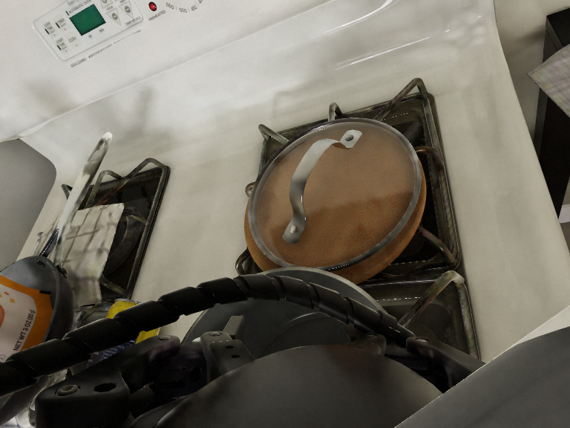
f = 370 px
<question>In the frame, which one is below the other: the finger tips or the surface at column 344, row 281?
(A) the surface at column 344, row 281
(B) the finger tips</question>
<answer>B</answer>
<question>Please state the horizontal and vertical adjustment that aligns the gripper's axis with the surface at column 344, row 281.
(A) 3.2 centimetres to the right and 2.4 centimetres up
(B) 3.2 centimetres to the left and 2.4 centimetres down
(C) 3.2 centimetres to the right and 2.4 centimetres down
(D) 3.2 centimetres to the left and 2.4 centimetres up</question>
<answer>A</answer>
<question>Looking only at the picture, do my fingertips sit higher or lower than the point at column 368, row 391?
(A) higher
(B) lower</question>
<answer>A</answer>
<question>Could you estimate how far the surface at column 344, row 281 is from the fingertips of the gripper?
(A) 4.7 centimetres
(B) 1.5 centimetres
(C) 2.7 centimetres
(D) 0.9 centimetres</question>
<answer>A</answer>
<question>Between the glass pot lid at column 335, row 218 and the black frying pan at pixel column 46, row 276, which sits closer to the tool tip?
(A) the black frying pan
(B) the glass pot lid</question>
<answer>B</answer>
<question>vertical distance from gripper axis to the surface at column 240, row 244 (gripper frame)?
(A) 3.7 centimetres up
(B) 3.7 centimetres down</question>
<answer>A</answer>
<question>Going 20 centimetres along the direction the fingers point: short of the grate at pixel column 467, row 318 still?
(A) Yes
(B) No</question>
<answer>B</answer>
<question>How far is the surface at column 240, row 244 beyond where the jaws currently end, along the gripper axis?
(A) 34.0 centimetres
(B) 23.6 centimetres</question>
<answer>B</answer>
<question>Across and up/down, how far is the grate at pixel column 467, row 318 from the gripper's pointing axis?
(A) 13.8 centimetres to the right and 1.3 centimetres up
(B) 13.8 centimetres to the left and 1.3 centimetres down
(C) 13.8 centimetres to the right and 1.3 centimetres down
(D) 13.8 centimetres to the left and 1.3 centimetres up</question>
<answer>C</answer>
